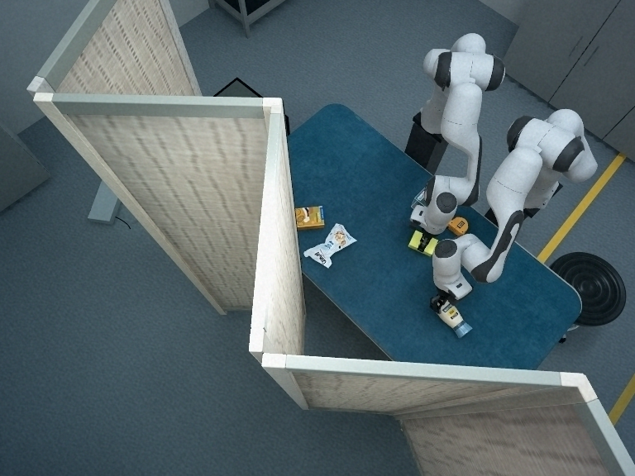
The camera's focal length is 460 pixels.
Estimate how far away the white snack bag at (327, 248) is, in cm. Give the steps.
Physical size ≈ 17.3 cm
Opposite edges: (315, 260), (346, 231)
Size in pixels = √((346 − 315)² + (260 − 231)²) = 42 px
Depth = focal length × physical size / size in pixels = 460 × 17.3 / 42 = 189.5 cm
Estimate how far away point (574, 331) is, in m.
2.422
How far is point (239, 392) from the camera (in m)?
2.311
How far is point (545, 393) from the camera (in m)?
0.745
